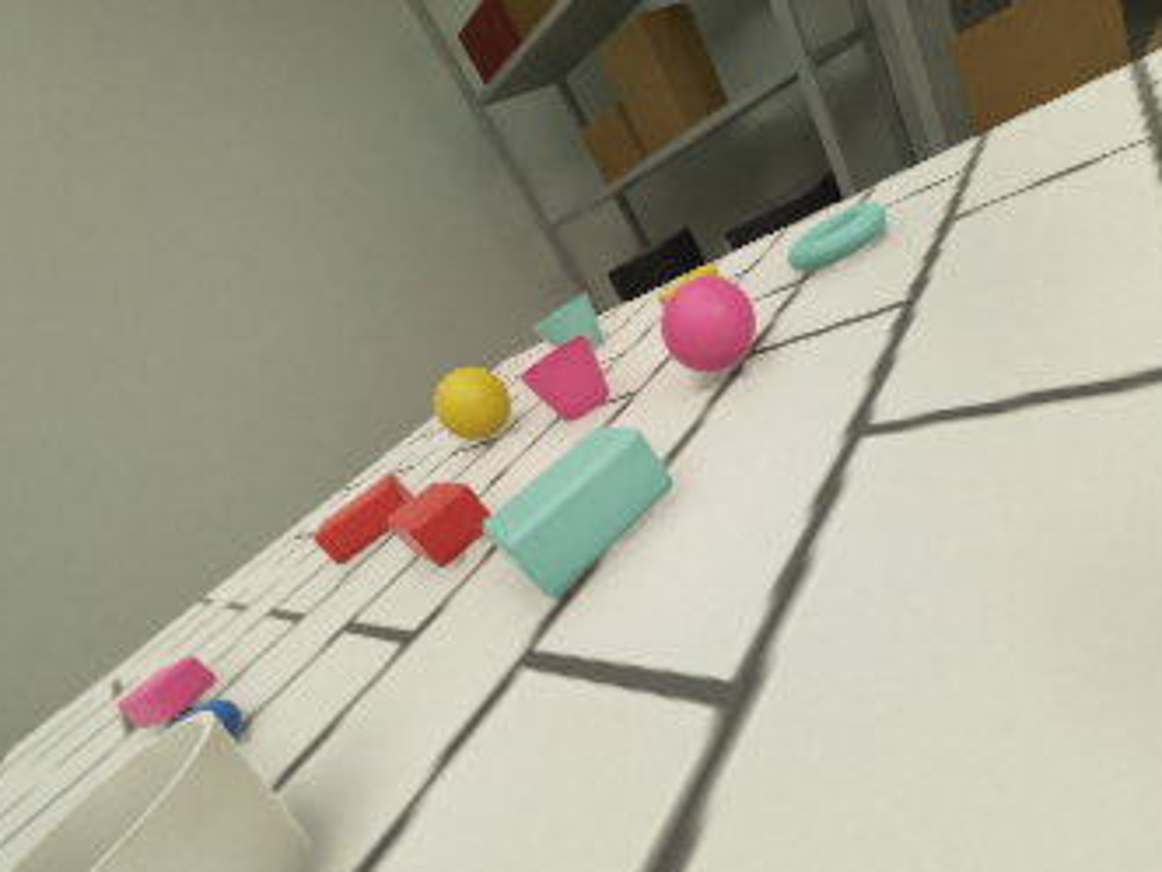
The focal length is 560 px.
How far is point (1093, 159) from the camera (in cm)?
20.6
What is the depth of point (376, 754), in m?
0.14
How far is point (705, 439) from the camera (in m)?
0.19
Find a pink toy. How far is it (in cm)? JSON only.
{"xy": [568, 369], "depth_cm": 28.7}
